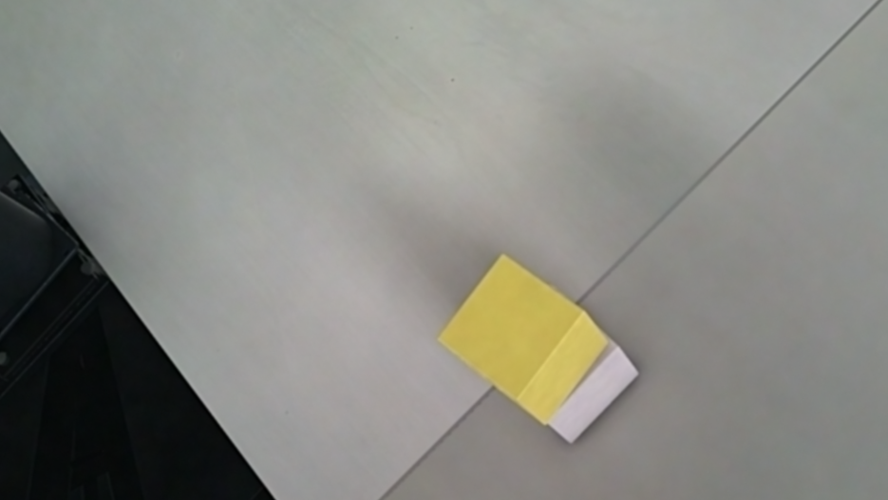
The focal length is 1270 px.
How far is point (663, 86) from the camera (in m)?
0.85
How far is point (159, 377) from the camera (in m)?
1.53
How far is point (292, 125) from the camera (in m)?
0.93
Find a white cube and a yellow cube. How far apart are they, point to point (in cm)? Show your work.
White cube: pixel (618, 372), depth ≈ 75.3 cm
Yellow cube: pixel (518, 311), depth ≈ 69.0 cm
Difference in the image plane ≈ 7.5 cm
Depth difference = 75.3 - 69.0 = 6.3 cm
Total distance = √(difference in the image plane² + depth difference²) = √(7.5² + 6.3²) = 9.8 cm
